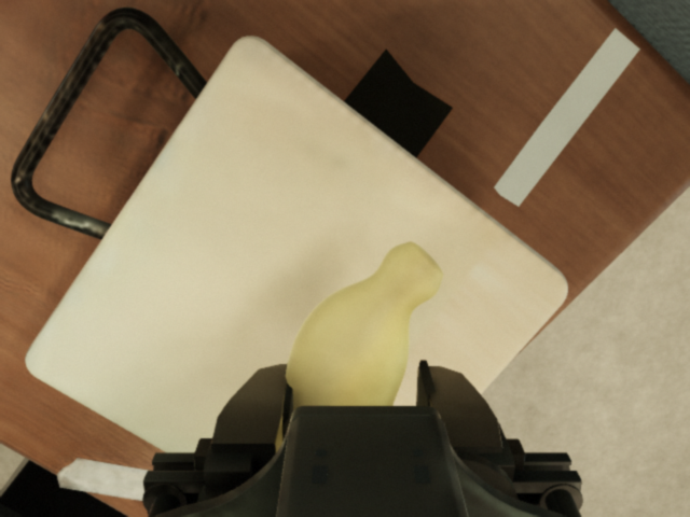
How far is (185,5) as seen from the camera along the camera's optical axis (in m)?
0.279

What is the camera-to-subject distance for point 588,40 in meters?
0.288

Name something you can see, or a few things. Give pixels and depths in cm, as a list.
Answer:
- sliding drawer (17, 180): 25.9 cm
- yellow banana toy (358, 358): 15.2 cm

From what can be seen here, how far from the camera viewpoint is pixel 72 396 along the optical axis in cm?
23.1

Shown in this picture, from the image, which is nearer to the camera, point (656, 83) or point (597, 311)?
point (656, 83)

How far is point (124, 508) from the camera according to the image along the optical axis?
14.78 inches

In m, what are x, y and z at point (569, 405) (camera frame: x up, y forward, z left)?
(-0.275, 1.136, -0.420)

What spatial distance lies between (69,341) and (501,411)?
1028 millimetres

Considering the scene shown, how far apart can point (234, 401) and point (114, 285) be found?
3.47 inches

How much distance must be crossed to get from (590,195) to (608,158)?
0.066 ft

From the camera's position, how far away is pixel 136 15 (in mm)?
239

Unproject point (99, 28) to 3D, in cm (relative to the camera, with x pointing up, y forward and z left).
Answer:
(9.1, 24.1, 9.7)

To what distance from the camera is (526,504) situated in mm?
120

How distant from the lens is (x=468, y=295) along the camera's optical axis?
220 millimetres

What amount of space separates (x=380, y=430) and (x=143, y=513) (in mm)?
327

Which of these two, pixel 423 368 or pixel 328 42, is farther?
pixel 328 42

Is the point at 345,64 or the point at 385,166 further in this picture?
the point at 345,64

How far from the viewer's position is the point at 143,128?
297 millimetres
